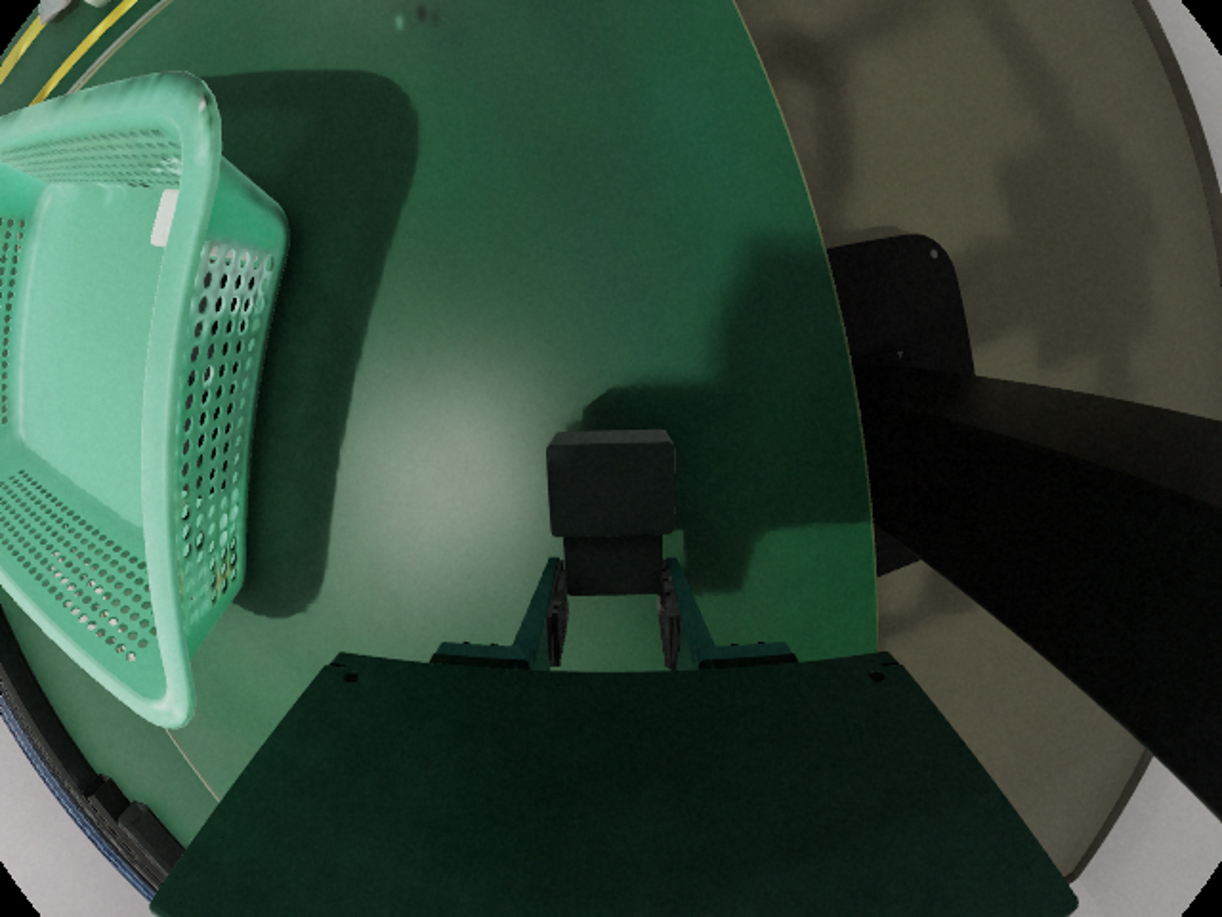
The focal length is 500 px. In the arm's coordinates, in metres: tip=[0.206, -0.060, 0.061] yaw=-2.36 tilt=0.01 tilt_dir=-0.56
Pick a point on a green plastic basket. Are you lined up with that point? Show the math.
Green plastic basket: pixel (83, 341)
Where the gripper would land: (612, 548)
Offset right in the picture ≈ -0.385 m
Offset up in the picture ≈ 0.133 m
Picture right, in the arm's axes = (cos(yaw), sin(yaw)) = (cos(-2.36), sin(-2.36)) = (-0.710, -0.704)
Picture up, in the arm's axes = (-sin(yaw), cos(yaw)) = (0.704, -0.710)
Move = offset right × picture right + offset up × picture up = -0.385 × (-0.710, -0.704) + 0.133 × (0.704, -0.710) = (0.367, 0.177) m
New position = tip + move = (0.206, -0.060) + (0.367, 0.177) = (0.573, 0.117) m
Length of the move = √(0.367² + 0.177²) = 0.407 m
Lined up (within 0.02 m)? 0.407 ≥ 0.02, so no
